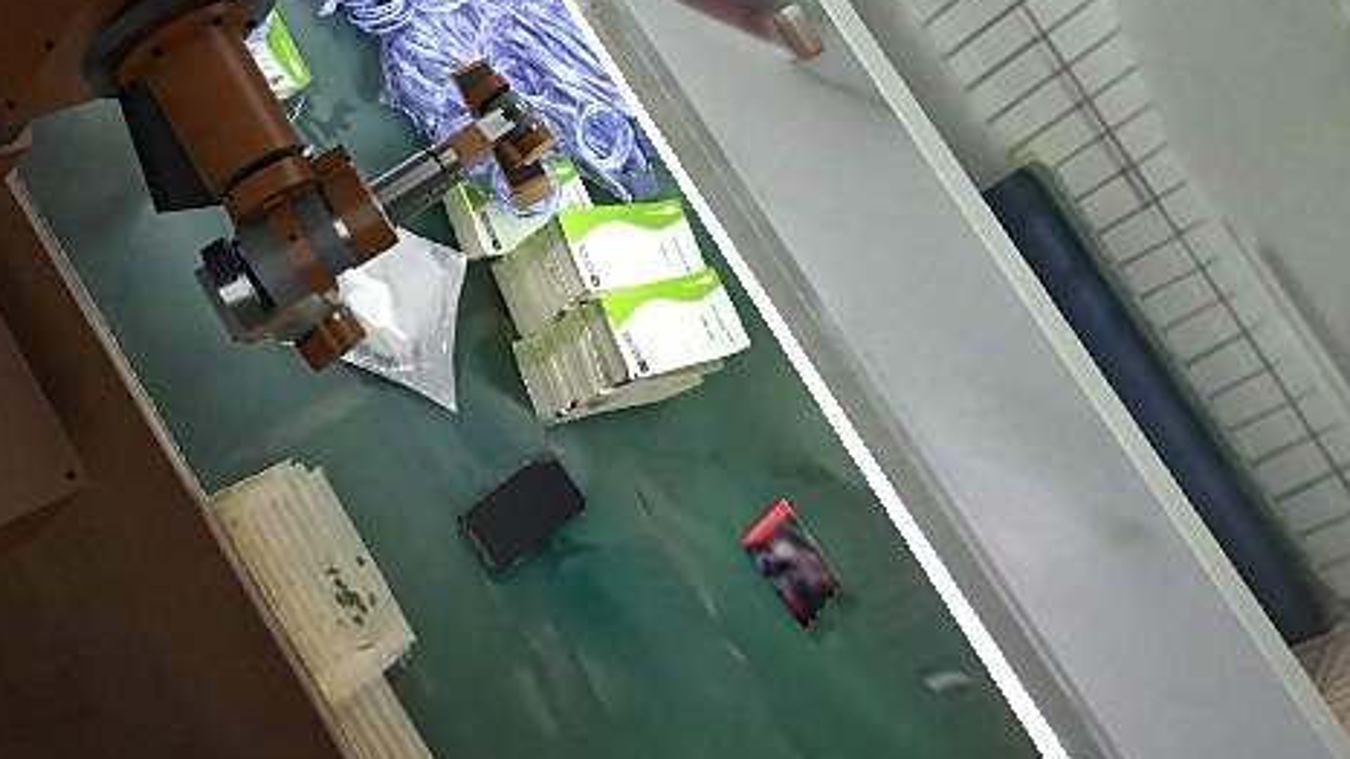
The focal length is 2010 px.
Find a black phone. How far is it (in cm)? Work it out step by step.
Pixel: (537, 482)
Endpoints: (501, 483), (545, 541)
Size in the image = √((545 - 501)² + (541 - 483)²) = 73 px
Actual size ≈ 7.9 cm
Distance from the camera = focal length × actual size / size in the image = 2010 × 7.9 / 73 = 217.5 cm
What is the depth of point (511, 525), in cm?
219.2
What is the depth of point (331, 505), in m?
2.098
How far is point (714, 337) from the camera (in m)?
2.285
